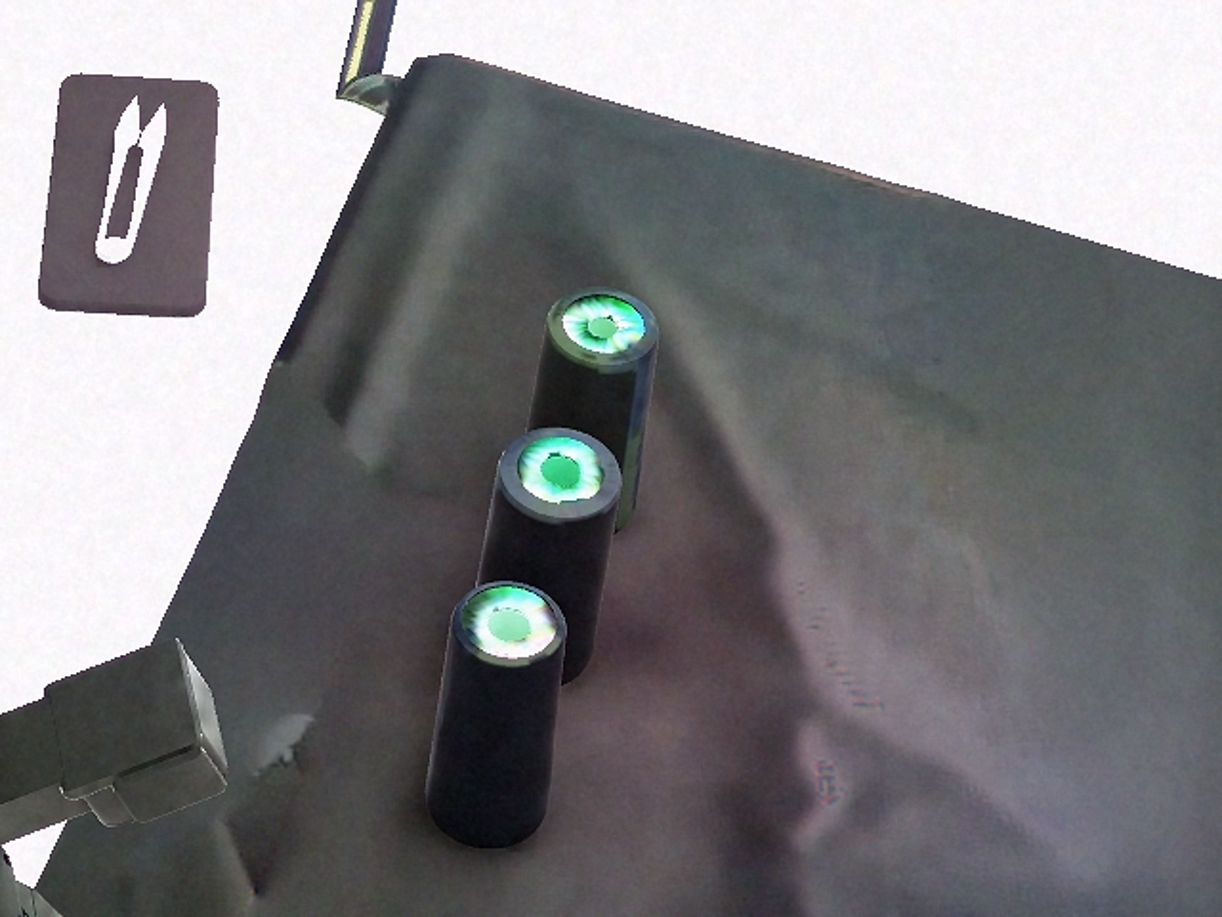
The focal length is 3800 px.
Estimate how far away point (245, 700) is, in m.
1.618
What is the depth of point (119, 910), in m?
1.536
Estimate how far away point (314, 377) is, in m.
1.751
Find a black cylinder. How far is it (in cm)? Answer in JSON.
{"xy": [491, 810], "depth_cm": 155.5}
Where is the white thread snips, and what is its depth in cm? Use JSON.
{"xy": [119, 249], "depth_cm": 178.4}
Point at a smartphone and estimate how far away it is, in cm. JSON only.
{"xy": [77, 178], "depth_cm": 182.1}
